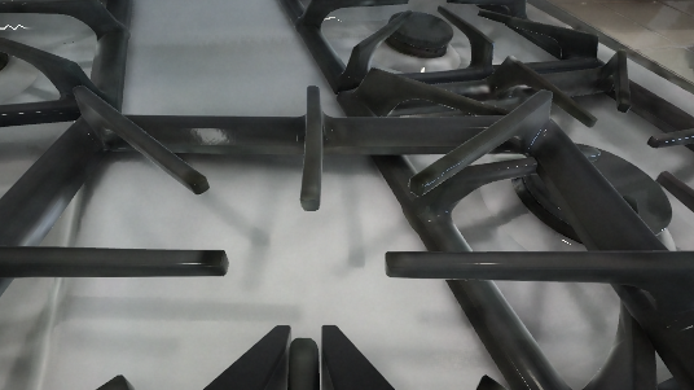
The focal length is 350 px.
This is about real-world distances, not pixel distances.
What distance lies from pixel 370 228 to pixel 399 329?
0.050 meters

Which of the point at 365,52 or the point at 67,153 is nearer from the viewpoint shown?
the point at 67,153

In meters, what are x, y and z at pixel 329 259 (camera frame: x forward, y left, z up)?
(0.160, 0.009, -0.029)

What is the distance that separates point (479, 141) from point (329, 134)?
7.4 cm

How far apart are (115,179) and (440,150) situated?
0.170 meters

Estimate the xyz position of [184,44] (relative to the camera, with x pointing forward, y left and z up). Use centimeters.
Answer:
(27.4, 13.3, 12.3)

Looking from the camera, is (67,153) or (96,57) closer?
(67,153)

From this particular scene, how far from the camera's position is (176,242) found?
153 millimetres

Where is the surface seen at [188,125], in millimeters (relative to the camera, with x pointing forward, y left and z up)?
(181, 85, 37)

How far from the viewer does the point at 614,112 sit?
314 millimetres

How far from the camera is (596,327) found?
0.187 metres

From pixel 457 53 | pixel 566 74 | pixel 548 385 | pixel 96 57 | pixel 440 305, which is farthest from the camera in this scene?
pixel 457 53

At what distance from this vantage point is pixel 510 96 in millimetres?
282

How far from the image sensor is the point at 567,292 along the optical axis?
0.198m

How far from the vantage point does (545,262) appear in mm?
103

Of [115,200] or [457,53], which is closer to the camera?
[115,200]

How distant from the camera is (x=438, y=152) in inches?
7.53

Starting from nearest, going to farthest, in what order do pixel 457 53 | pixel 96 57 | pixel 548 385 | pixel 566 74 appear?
pixel 548 385 → pixel 96 57 → pixel 566 74 → pixel 457 53

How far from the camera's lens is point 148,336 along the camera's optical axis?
0.411 ft

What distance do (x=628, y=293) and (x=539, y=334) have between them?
2.31 inches

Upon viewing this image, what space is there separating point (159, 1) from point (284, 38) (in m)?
0.136

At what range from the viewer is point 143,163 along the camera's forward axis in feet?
0.595

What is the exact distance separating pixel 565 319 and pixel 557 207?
0.062 meters
